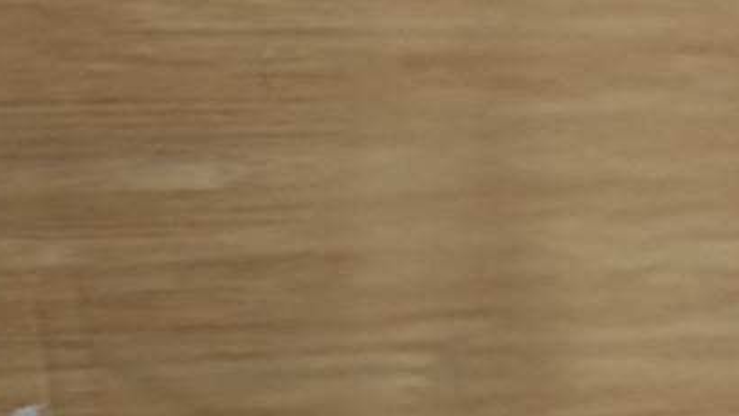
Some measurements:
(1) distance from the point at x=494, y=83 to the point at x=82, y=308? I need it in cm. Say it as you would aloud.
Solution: eight centimetres
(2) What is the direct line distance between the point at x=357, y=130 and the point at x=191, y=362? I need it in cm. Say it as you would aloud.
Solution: five centimetres
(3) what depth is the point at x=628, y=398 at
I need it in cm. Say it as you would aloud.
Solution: twenty-three centimetres
